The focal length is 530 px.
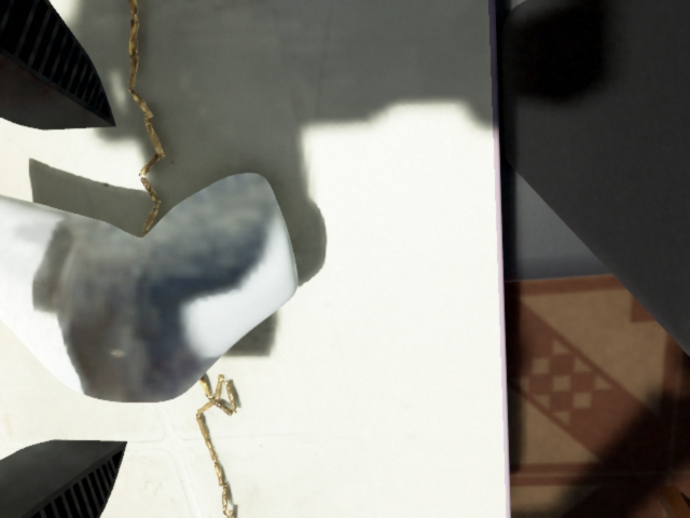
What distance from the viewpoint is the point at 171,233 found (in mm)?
160

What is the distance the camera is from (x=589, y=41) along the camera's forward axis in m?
0.287

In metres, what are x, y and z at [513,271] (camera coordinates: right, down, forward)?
(0.208, 0.015, 0.651)

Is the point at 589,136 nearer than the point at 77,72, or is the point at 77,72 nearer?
the point at 77,72

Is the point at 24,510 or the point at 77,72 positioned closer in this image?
the point at 24,510

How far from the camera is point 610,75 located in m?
0.260

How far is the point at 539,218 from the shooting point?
62.0 centimetres

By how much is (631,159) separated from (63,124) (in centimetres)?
23.2

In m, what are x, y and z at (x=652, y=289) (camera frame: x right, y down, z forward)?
(0.135, 0.013, 0.232)

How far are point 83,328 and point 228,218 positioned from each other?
0.053m

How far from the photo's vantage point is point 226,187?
0.591ft

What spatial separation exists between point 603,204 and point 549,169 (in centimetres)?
12.0

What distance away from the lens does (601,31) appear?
10.56 inches

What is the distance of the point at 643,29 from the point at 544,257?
442 mm

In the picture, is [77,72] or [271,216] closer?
[77,72]

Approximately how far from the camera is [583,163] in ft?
1.030

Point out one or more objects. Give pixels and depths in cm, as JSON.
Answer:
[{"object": "gold link chain", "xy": [152, 135], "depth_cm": 20.0}, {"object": "white cushion", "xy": [152, 315], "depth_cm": 14.9}]

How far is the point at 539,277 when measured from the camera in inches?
26.09
